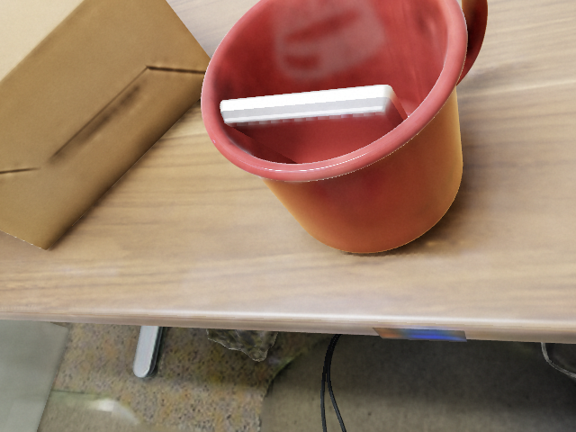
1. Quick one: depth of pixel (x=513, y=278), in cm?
17.7
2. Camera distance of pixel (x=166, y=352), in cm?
123.2
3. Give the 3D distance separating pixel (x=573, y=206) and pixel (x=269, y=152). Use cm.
12.4
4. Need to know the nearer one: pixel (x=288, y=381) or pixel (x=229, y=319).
pixel (x=229, y=319)
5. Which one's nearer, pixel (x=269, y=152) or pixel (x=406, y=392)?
pixel (x=269, y=152)
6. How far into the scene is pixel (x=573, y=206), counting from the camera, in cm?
18.0
